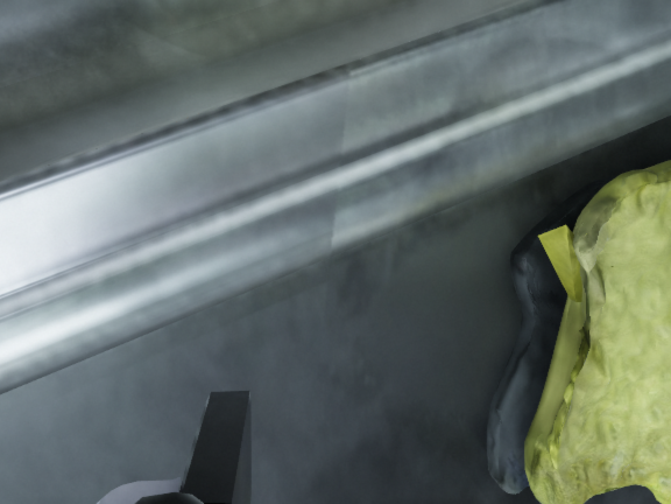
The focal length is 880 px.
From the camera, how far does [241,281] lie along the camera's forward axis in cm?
21.4

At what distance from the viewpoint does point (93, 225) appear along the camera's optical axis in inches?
7.76

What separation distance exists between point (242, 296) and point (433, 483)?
8.7 cm

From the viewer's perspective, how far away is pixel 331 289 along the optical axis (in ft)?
0.760

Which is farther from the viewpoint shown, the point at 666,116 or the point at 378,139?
the point at 666,116

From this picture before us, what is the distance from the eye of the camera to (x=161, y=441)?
22.1 centimetres

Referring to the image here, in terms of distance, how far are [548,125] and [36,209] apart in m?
0.135

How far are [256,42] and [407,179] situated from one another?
0.107 meters

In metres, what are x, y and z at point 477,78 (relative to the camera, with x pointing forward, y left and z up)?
(0.232, -0.037, 0.045)

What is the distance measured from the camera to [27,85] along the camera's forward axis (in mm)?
290

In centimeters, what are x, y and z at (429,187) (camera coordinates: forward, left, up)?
(22.9, -2.4, 1.7)

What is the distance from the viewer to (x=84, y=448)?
0.697 feet

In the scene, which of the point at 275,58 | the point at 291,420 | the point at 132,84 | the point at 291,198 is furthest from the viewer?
the point at 132,84

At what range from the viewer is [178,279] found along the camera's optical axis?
20.5 cm

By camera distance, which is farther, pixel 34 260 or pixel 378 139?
pixel 378 139

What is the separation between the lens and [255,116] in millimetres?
207

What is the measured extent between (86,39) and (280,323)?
0.454 feet
